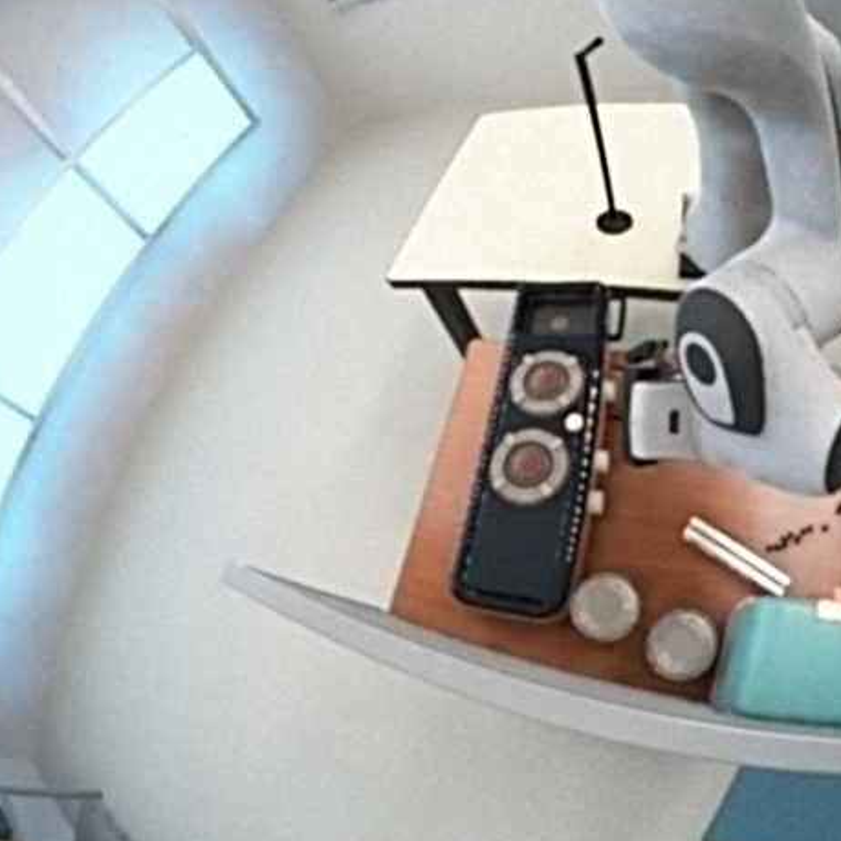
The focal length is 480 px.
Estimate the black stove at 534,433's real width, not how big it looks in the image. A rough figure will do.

15 cm.

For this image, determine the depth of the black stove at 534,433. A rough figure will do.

55 cm.

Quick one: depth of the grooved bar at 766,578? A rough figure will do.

42 cm.

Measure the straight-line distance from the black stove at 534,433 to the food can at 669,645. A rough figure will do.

28 cm.

